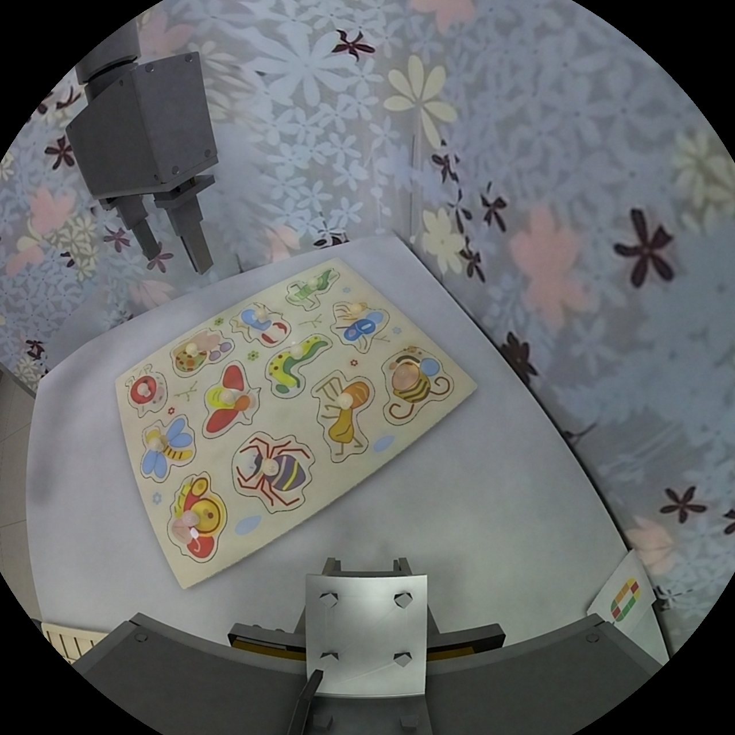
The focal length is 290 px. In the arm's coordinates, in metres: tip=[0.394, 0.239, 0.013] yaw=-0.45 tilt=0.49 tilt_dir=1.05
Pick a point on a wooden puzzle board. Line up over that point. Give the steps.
Wooden puzzle board: pixel (235, 544)
Going straight down, the gripper lands at: (364, 564)
Offset right in the image ≈ -0.093 m
Offset up in the image ≈ 0.006 m
Image right, in the arm's axes = (cos(yaw), sin(yaw)) = (cos(-0.45), sin(-0.45)) = (0.900, -0.435)
Image up, in the arm's axes = (-sin(yaw), cos(yaw)) = (0.435, 0.900)
Move = offset right × image right + offset up × image up = -0.093 × (0.900, -0.435) + 0.006 × (0.435, 0.900) = (-0.081, 0.046) m
Goal = tip + move = (0.394, 0.239) + (-0.081, 0.046) = (0.313, 0.285) m
Distance to move = √((-0.081)² + 0.046²) = 0.093 m
Lined up to begin with (within 0.02 m)? 0.093 ≥ 0.02, so no
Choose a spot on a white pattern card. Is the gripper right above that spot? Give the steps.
White pattern card: pixel (619, 575)
Going straight down, the gripper lands at: (364, 564)
Offset right in the image ≈ 0.233 m
Offset up in the image ≈ -0.061 m
Image right, in the arm's axes = (cos(yaw), sin(yaw)) = (cos(-0.45), sin(-0.45)) = (0.900, -0.435)
Image up, in the arm's axes = (-sin(yaw), cos(yaw)) = (0.435, 0.900)
Move = offset right × image right + offset up × image up = 0.233 × (0.900, -0.435) + (-0.061) × (0.435, 0.900) = (0.183, -0.156) m
Goal = tip + move = (0.394, 0.239) + (0.183, -0.156) = (0.577, 0.083) m
Distance to move = √(0.183² + (-0.156)²) = 0.240 m
Lined up (within 0.02 m)? 0.240 ≥ 0.02, so no
